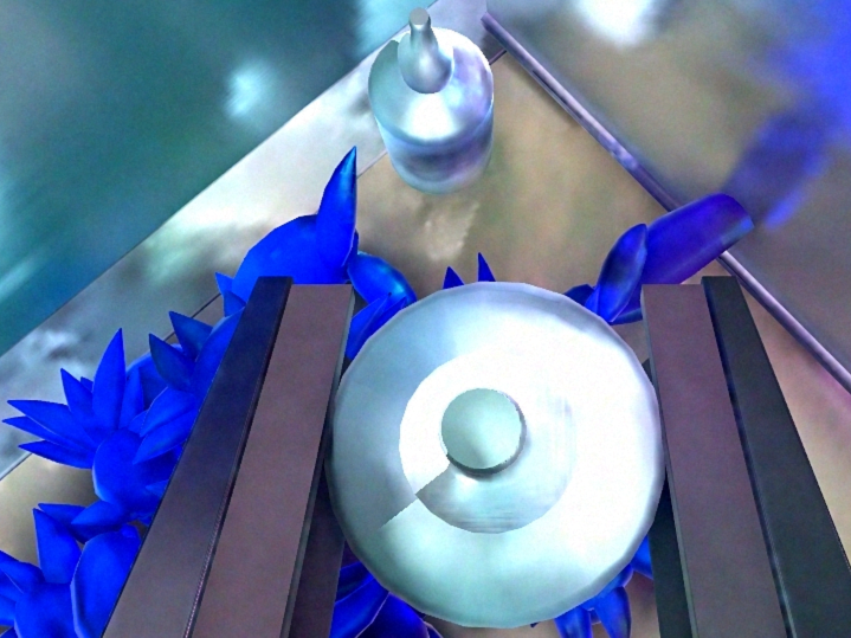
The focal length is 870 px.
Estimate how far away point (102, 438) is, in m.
0.251
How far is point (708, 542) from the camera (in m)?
0.081
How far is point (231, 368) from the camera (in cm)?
9.6
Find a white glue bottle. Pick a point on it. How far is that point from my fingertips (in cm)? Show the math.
Where the fingertips would meet: at (498, 334), depth ≈ 11.4 cm
White glue bottle: at (437, 156), depth ≈ 26.4 cm
Forward = object depth − fingertip depth = 26.4 − 11.4 = 15.0 cm
Right of the fingertips ≈ -2.1 cm
Down from the fingertips ≈ -4.8 cm
Distance = √(forward² + right² + down²) = √(15.0² + (-2.1)² + (-4.8)²) = 15.9 cm
